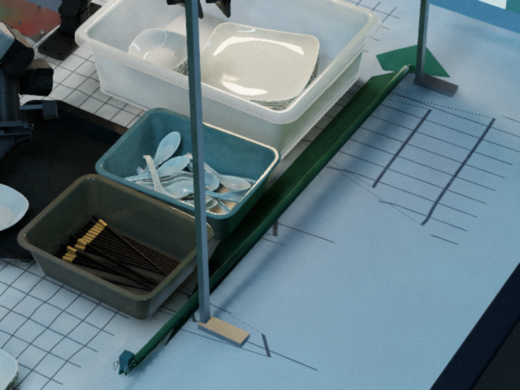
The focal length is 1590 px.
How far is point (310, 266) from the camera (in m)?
2.937
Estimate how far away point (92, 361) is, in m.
2.768
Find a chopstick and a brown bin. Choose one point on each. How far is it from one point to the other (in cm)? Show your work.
Chopstick: pixel (123, 240), depth ~ 296.8 cm
Brown bin: pixel (36, 236), depth ~ 290.2 cm
Offset in the image plane ~ 15.1 cm
Depth offset = 296.8 - 290.2 = 6.6 cm
Straight-line distance = sqrt(offset in the image plane**2 + depth offset**2) = sqrt(15.1**2 + 6.6**2) = 16.5 cm
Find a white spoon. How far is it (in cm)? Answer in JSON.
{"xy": [169, 166], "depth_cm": 310.6}
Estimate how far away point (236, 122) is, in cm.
313.4
